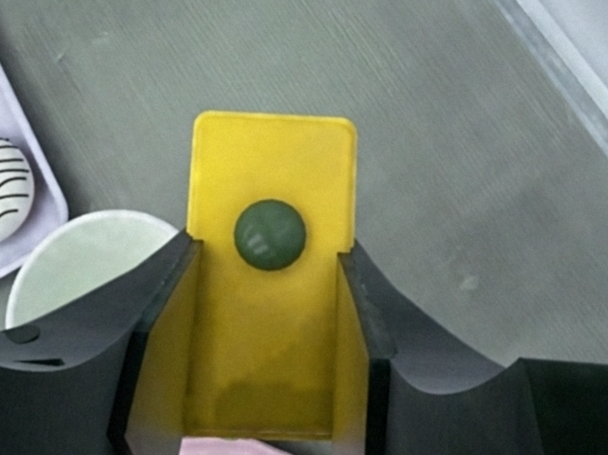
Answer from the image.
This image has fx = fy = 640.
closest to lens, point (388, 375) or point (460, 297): point (388, 375)
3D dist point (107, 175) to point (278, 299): 28 cm
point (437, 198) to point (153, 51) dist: 19 cm
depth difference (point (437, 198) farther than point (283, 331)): 23 cm
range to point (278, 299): 13 cm
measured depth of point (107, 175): 39 cm
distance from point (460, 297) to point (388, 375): 28 cm
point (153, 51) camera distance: 40 cm
